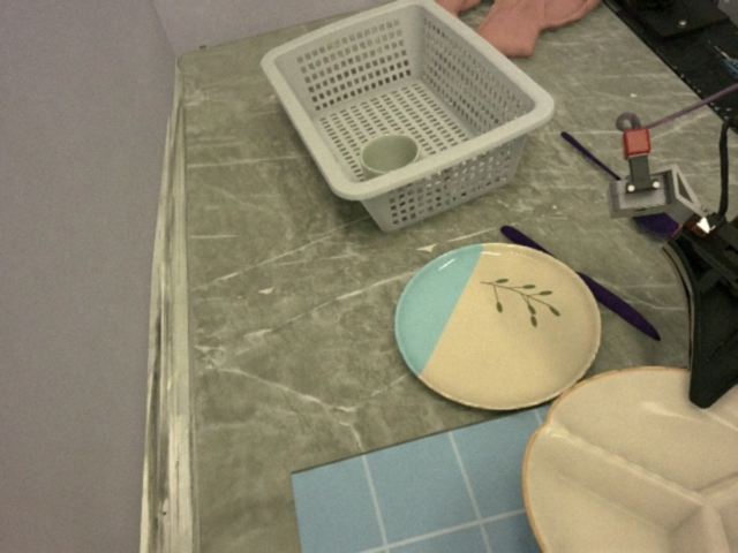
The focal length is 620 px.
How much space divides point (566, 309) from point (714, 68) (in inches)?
18.73

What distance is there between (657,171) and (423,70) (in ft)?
1.793

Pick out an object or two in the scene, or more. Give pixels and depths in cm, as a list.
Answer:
- plastic basket [283, 81]: 81.3 cm
- purple knife [630, 312]: 63.3 cm

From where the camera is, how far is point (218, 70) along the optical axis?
1.064 m

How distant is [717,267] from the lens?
42.6cm

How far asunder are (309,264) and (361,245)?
67 mm

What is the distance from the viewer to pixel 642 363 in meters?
0.598

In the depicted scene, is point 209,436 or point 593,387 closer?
point 593,387

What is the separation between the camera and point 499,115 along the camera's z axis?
0.771 m

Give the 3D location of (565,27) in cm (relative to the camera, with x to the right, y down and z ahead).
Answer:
(31.4, -39.9, 98.8)

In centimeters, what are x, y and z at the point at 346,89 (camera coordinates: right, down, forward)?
(-3.4, -28.0, 92.5)

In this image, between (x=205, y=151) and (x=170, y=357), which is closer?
(x=170, y=357)

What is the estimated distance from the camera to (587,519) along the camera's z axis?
392 mm

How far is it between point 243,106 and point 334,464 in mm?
626

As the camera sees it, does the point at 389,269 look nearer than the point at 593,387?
No

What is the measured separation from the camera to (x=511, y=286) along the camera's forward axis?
0.675m

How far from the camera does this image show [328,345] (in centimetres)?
66.7

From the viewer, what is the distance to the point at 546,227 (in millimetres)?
726
